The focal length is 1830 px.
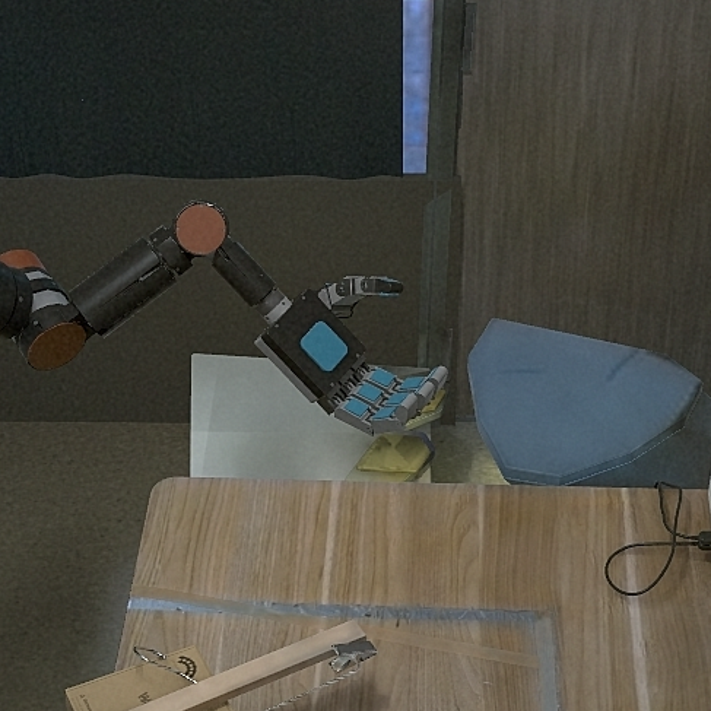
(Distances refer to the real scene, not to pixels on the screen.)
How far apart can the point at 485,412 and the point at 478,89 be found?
1.936 feet

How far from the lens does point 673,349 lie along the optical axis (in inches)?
138.05

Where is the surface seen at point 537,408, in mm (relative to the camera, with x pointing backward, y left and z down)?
(-3001, -300, 86)

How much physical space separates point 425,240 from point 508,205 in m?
0.17

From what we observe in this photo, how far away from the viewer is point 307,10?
122.09 inches

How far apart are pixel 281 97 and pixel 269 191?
0.19 meters

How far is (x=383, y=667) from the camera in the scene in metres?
1.95

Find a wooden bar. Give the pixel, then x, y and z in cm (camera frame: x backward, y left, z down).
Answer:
(327, 646), at (-186.7, 2.8, 29.7)

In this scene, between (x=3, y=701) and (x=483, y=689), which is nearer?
(x=483, y=689)

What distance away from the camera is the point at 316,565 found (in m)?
2.07

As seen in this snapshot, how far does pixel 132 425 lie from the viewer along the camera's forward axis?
3.64 metres

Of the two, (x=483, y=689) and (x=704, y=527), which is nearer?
(x=483, y=689)

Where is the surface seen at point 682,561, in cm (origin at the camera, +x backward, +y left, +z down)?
(-207.1, -37.1, 23.4)

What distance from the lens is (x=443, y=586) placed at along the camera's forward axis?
204.5cm

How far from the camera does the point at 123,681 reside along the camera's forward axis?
185.0 cm

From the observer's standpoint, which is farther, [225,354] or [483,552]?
[225,354]

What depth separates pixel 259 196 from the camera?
10.866 ft

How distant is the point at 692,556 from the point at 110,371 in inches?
68.38
